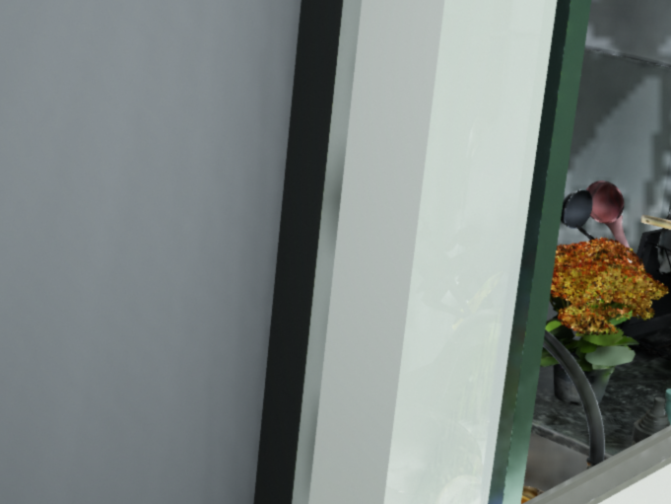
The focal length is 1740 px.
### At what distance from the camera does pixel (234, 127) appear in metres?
1.47

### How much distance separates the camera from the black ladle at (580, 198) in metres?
3.08

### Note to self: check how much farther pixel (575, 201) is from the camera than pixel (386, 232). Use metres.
1.58

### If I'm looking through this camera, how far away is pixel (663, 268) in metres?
3.02

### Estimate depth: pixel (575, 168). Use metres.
3.50

